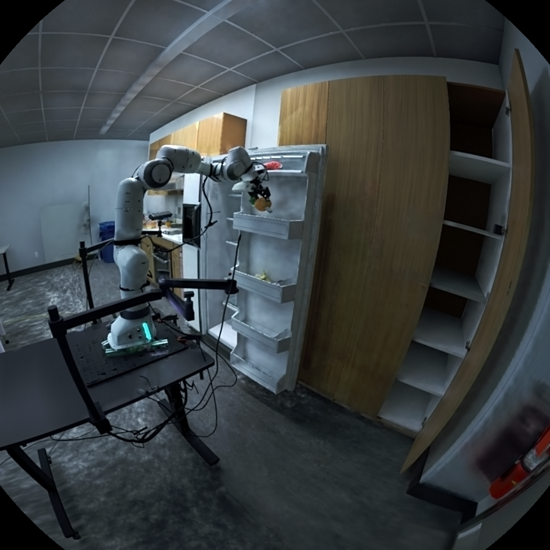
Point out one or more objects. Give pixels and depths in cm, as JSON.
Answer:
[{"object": "tall cupboard door", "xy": [304, 104], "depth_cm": 120.5}, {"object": "open cupboard door", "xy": [510, 266], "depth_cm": 57.3}]

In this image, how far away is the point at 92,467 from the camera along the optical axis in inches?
30.55

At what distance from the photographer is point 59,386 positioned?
541 millimetres

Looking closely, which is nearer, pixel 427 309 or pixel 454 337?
pixel 454 337

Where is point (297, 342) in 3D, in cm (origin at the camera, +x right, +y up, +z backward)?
(14.0, -41.3, -141.9)

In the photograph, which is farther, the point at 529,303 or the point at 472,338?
the point at 472,338

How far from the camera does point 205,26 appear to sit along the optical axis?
37.59 inches

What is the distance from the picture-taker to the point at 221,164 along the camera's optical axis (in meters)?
1.021

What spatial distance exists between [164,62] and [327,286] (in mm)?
2361

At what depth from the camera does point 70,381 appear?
0.584m

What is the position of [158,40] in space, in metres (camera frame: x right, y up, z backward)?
(-0.927, 1.865, -1.060)

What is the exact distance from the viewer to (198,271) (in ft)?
6.447

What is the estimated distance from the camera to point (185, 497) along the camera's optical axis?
2.629 ft

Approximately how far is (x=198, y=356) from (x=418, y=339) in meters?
1.109

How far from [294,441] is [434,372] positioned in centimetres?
101.7

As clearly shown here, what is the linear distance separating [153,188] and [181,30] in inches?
61.39

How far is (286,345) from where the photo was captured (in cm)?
136.0

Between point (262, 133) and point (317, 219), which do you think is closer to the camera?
point (317, 219)
